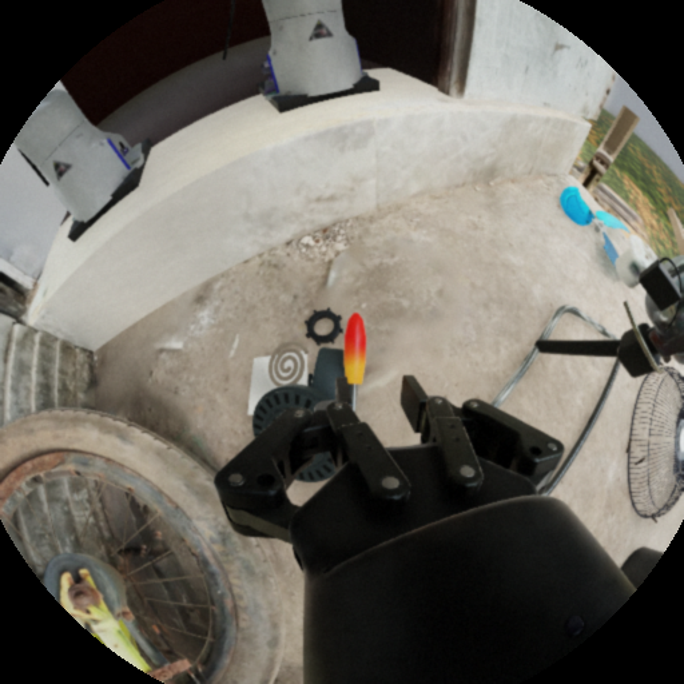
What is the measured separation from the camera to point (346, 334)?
28.3 centimetres

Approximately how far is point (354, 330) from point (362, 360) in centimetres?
3.2

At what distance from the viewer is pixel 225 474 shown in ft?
0.239

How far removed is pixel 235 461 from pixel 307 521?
0.034 meters

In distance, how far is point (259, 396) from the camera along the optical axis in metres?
0.327

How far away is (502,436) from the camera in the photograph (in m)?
0.100

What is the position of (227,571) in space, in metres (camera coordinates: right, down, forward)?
(-0.127, 0.255, 0.198)

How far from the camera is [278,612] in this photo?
0.186 meters

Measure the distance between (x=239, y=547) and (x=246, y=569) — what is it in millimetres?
29

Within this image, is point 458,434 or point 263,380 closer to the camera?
point 458,434

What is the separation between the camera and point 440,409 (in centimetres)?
11.6

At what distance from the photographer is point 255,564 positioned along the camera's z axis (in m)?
0.218

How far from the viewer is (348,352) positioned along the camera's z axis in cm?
27.8

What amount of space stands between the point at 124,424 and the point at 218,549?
0.189m

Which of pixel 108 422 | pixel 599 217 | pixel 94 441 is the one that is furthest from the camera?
pixel 599 217

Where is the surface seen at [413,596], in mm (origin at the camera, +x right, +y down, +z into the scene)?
(10, 37, 25)

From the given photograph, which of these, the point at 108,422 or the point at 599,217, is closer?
the point at 108,422
